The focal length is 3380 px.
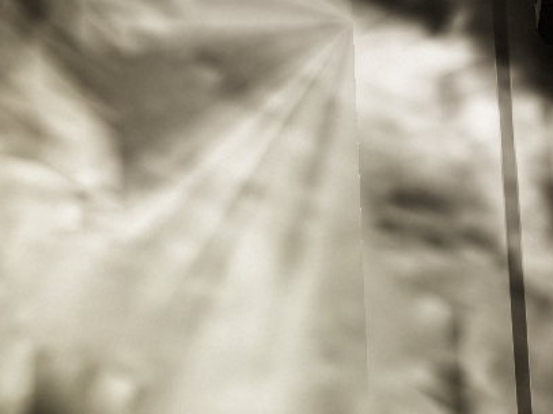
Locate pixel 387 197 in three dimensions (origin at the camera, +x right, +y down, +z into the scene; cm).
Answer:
(1.9, -0.2, 58.2)

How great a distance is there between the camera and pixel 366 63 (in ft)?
1.946

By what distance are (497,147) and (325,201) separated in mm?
32

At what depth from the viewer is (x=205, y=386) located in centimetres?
56.5

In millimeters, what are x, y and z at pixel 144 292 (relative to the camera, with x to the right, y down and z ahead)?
(-22, 15, 573)

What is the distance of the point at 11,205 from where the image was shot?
57.9 cm

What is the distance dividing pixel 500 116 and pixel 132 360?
0.259 ft

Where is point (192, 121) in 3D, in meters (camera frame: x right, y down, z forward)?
(-0.015, -0.015, 0.587)

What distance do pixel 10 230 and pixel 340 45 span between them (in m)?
0.068

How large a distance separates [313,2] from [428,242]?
0.051 metres

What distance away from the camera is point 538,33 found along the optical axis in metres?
0.569

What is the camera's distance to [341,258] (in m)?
0.576

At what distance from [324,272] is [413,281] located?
0.050 feet

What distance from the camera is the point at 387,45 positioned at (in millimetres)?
595

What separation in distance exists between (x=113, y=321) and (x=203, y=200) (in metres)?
0.027

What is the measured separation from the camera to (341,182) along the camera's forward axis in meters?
0.583

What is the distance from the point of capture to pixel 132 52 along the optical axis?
593 mm

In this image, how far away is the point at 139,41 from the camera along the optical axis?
1.950 feet
